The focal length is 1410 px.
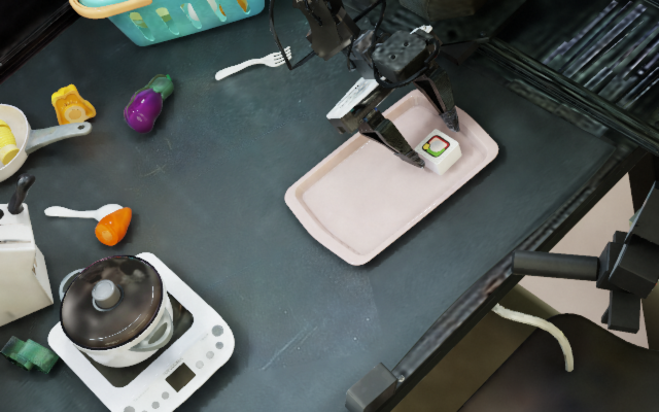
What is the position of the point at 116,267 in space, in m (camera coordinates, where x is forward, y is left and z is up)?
(1.506, 0.228, -0.066)

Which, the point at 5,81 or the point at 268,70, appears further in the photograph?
the point at 5,81

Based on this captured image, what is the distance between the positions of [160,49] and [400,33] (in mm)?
456

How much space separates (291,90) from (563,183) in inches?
14.72

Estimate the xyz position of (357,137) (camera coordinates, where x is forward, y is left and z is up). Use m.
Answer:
(1.640, -0.033, 0.080)

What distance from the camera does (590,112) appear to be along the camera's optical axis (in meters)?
1.58

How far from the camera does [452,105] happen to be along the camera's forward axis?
158.1 centimetres

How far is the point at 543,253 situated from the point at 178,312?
0.43 m

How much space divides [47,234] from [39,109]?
8.15 inches

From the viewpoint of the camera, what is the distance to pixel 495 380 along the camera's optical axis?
5.513 ft

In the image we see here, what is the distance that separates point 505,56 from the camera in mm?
1646

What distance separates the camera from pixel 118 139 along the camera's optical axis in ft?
5.76

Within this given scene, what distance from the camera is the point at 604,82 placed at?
1.61 metres

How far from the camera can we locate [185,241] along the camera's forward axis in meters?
1.63

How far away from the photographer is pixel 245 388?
1.50 m

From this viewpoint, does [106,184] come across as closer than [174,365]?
No

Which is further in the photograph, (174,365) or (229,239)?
(229,239)
